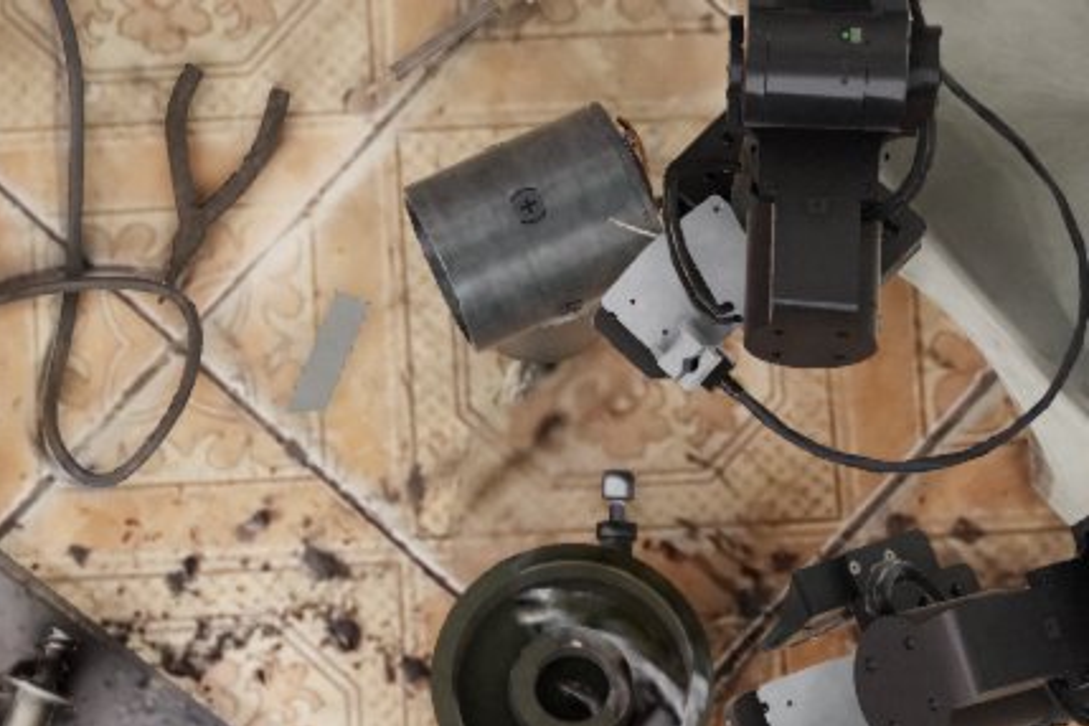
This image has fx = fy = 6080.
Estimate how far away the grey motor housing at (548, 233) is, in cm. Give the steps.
True span ≈ 8.4 cm
Opposite edges: (507, 139), (580, 306)
Span in pixels = √((580 - 507)² + (306 - 139)²) = 182 px
Depth = focal length × true span / span in pixels = 6080 × 8.4 / 182 = 280.6 cm
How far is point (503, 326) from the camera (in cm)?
280.3
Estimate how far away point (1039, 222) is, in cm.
278.7
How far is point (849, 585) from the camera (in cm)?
252.5
